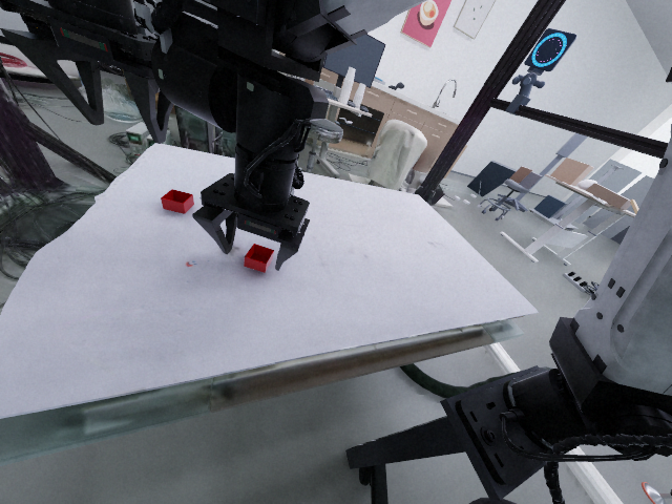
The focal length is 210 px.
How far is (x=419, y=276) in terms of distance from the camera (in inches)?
16.15

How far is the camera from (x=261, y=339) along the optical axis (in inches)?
9.11

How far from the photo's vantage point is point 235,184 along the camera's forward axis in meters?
0.206

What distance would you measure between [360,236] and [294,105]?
31.2 cm

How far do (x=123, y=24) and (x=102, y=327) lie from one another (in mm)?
285

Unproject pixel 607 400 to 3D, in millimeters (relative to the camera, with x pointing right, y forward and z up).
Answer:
(221, 168, -121)

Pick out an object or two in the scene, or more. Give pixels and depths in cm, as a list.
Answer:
- red toy building brick [184, 204]: 32.1 cm

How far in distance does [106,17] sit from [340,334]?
387 millimetres

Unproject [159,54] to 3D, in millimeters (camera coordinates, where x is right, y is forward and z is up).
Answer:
(-142, 165, 158)

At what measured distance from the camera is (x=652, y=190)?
0.132m

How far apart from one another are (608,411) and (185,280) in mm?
428

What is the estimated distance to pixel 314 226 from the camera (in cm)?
42.1

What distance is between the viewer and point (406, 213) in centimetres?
61.8

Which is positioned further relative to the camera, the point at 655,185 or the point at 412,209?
the point at 412,209

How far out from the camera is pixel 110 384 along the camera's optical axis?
169 mm

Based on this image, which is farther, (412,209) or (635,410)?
(412,209)

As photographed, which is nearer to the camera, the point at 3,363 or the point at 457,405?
the point at 3,363

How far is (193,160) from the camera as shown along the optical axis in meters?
0.458
